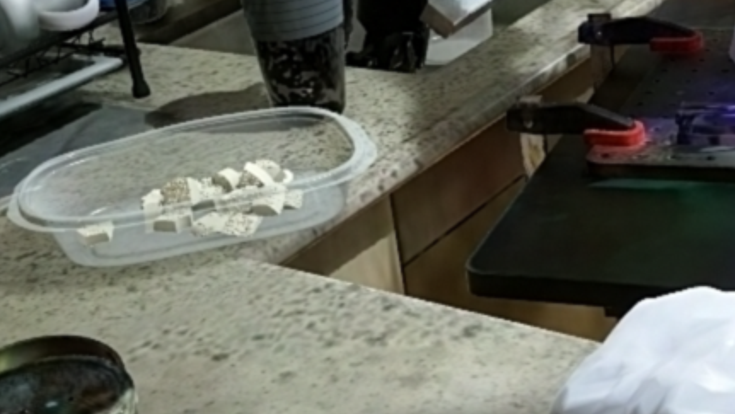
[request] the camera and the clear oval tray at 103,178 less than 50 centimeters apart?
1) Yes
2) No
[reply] 2)
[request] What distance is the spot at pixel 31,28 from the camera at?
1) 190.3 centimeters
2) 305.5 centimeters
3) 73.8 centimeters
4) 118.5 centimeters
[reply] 4)
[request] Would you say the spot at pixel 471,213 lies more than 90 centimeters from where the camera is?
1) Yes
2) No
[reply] 1)
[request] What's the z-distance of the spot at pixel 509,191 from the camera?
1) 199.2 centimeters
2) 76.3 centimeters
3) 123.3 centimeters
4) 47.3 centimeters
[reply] 3)
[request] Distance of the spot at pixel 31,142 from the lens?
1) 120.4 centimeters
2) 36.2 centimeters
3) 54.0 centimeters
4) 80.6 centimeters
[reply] 1)
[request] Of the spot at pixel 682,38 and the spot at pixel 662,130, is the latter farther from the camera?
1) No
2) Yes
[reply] 1)
